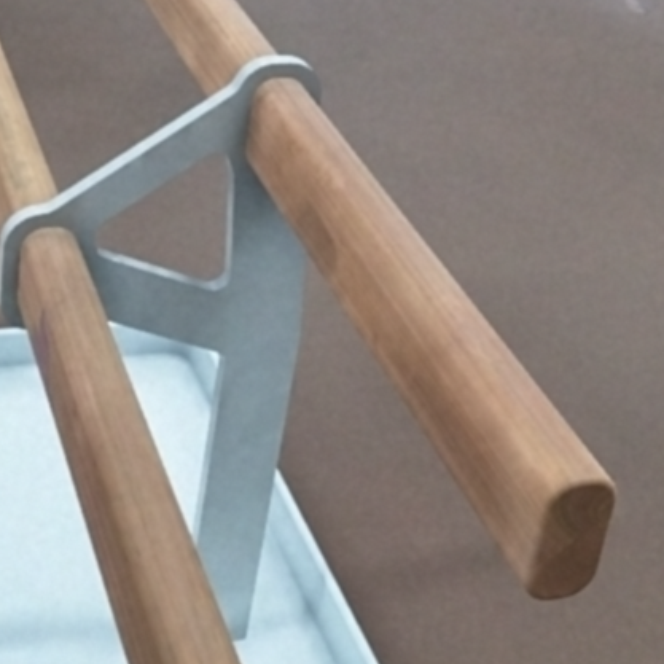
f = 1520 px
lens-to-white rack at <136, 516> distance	8.4in
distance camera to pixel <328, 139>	10.1in
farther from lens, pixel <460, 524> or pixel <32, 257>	Pixel <460, 524>
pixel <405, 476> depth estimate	16.5in
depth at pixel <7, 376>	16.8in
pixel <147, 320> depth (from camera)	11.6in
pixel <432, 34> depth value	28.3in
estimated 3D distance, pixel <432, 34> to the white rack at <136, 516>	21.2in
